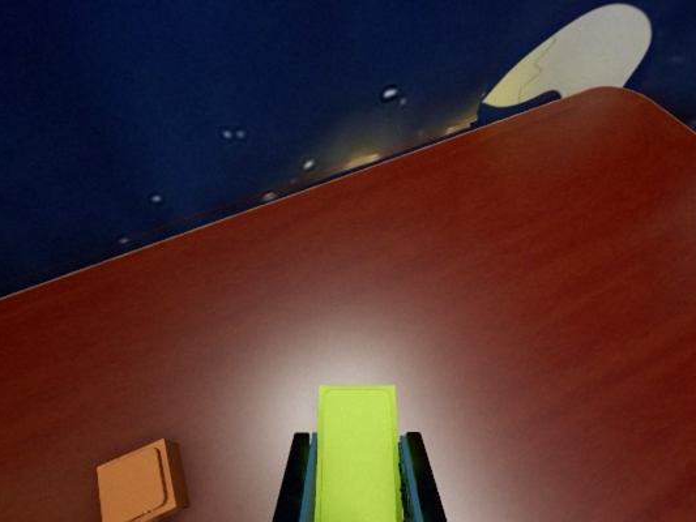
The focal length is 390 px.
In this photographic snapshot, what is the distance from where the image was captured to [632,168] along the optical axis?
1.028ft

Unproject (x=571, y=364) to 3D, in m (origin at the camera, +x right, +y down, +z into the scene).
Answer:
(0.133, 0.062, 0.232)

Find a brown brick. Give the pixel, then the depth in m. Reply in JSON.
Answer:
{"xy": [148, 499], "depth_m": 0.177}

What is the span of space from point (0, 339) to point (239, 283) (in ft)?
0.478

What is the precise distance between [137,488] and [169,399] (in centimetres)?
5.0

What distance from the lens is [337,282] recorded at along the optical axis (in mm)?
261

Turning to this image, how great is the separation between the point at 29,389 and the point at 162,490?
0.370 feet

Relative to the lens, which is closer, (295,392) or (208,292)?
(295,392)

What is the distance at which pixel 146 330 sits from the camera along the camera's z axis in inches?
9.60

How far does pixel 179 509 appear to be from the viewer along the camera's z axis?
0.625ft

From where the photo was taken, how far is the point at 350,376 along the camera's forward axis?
229 millimetres

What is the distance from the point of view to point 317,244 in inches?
10.88

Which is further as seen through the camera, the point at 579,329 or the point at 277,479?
the point at 579,329

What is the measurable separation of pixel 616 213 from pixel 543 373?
0.146 m

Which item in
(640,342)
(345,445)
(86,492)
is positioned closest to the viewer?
(345,445)

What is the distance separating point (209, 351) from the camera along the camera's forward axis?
0.777ft

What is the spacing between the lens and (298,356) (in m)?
0.235

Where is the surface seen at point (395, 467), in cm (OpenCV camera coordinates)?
(1.8, 7.8, 14.6)
